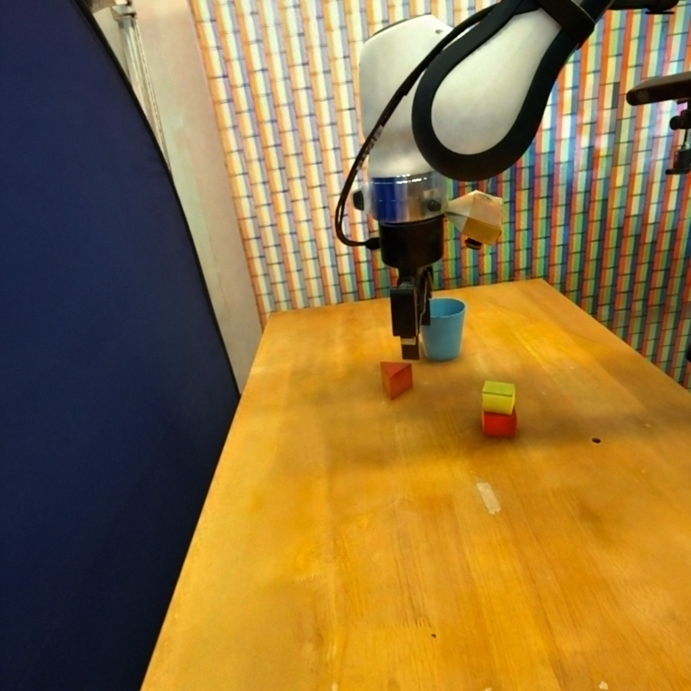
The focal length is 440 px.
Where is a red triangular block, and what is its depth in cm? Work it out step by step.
Location: (399, 374)
Edges: (395, 362), (398, 396)
Apparent size = sqrt((398 - 395)^2 + (396 - 362)^2) = 34 px
Real size: about 4.8 cm
Depth = focal length * real size / apparent size = 440 * 4.8 / 34 = 62.1 cm
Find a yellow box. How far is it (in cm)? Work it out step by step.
Location: (492, 398)
Edges: (481, 395), (514, 399)
Apparent size = sqrt((514 - 481)^2 + (399 - 395)^2) = 33 px
Real size: about 4.0 cm
Depth = focal length * real size / apparent size = 440 * 4.0 / 33 = 53.3 cm
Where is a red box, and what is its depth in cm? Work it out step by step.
Location: (500, 424)
Edges: (481, 419), (516, 419)
Apparent size = 516 - 481 = 35 px
Real size: about 4.0 cm
Depth = focal length * real size / apparent size = 440 * 4.0 / 35 = 50.3 cm
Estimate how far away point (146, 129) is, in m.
0.81
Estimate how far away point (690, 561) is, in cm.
36.3
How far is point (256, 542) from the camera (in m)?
0.44
